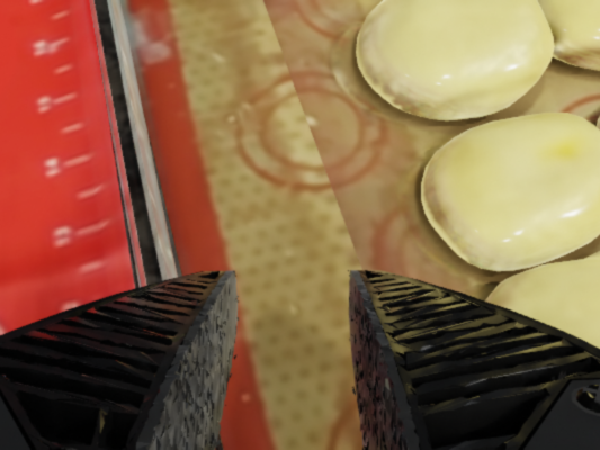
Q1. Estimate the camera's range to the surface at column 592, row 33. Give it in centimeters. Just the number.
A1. 24.9

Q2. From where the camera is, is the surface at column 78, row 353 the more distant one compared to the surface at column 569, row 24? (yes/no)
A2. no

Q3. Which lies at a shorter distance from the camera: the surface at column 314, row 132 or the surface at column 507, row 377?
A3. surface at column 507, row 377

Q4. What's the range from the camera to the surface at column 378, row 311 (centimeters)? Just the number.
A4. 10.7

